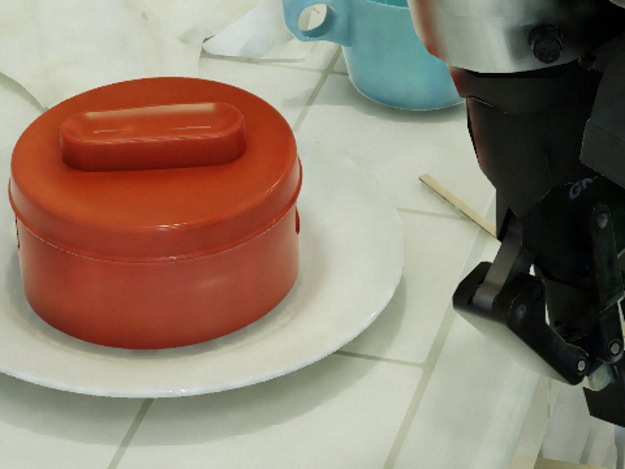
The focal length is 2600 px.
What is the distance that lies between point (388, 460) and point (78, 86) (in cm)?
30.6

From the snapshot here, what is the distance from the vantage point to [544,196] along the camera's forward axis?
3.019 feet

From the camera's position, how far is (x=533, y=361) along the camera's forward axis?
95.3cm

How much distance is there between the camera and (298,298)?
109.4 centimetres

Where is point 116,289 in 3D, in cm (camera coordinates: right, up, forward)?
(-7.9, -2.2, 105.1)

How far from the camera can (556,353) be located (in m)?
0.946

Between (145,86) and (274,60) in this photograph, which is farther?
(274,60)

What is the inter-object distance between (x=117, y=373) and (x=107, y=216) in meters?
0.063

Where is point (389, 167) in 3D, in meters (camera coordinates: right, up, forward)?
(0.036, 0.031, 1.200)

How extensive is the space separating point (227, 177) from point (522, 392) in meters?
0.149

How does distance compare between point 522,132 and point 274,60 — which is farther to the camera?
point 274,60

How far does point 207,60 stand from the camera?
1.284 m

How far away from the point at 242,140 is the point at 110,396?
0.119m

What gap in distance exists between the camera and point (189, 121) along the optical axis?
1.079 metres

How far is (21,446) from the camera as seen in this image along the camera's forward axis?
3.379 feet

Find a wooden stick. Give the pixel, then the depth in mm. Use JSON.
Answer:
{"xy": [460, 203], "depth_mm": 1168}

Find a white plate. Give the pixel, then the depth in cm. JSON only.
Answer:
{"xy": [5, 338], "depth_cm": 105.7}

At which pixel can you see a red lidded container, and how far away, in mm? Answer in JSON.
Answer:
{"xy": [129, 164], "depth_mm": 1069}

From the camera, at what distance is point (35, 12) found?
1.285 m

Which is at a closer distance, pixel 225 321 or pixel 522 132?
pixel 522 132
